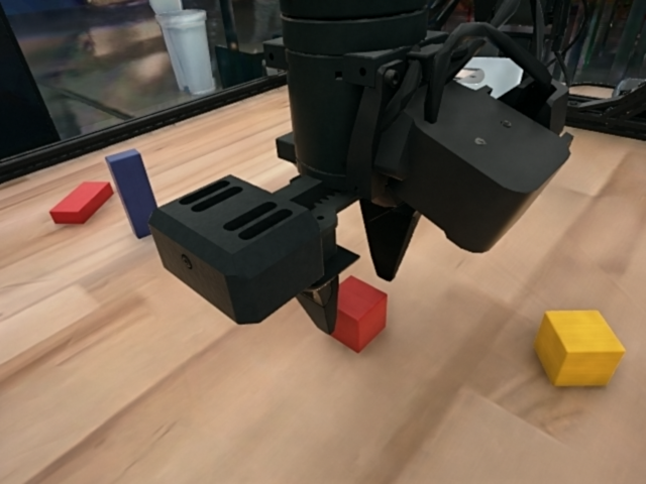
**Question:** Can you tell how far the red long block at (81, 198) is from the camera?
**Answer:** Approx. 418 mm.

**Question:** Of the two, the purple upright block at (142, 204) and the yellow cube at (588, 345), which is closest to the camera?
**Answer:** The yellow cube.

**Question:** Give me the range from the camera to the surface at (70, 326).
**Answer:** Approx. 296 mm.

